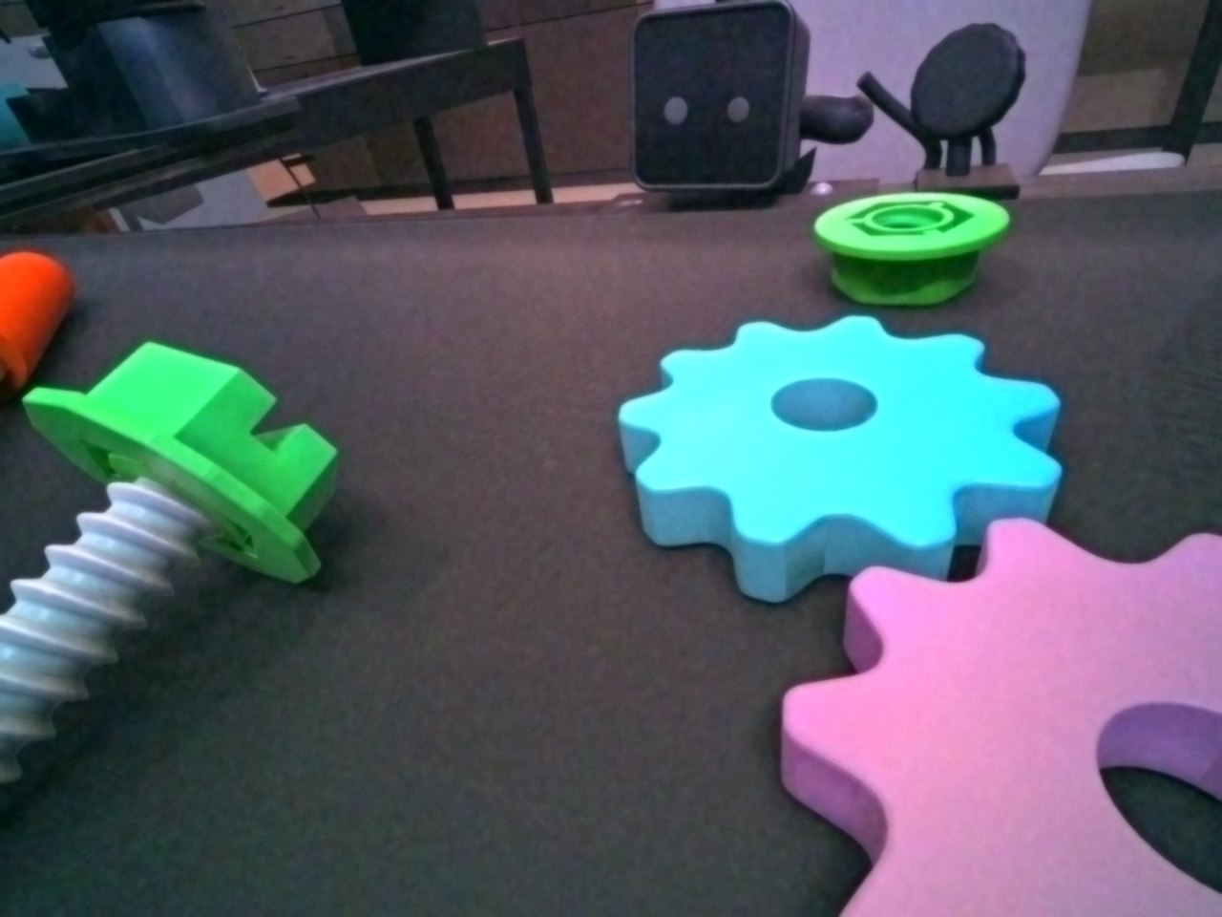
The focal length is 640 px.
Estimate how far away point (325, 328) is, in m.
0.161
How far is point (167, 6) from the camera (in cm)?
43.8
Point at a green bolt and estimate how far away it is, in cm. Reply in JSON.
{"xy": [174, 446], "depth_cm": 6.0}
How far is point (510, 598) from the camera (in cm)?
7.7
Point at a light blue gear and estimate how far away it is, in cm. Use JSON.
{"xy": [795, 501], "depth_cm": 6.9}
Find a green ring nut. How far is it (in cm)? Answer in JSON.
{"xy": [905, 248], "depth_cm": 11.3}
